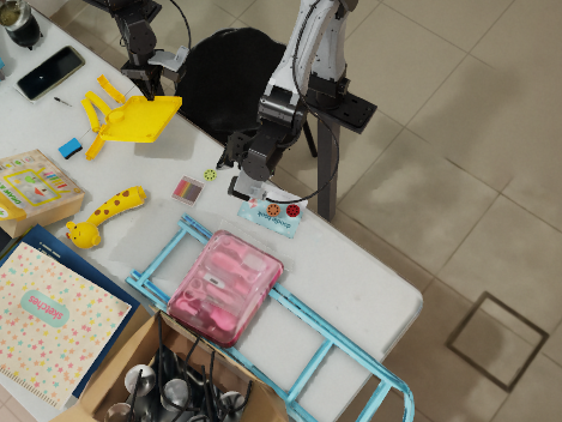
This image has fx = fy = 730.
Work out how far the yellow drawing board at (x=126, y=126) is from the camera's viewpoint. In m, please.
1.56 m.

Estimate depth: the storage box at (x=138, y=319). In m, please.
1.46 m.

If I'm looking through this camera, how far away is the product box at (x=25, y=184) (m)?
1.54 m.

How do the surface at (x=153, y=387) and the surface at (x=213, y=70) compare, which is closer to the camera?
The surface at (x=153, y=387).

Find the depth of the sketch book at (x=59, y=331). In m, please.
1.40 m.

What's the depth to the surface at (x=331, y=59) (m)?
1.50 m.

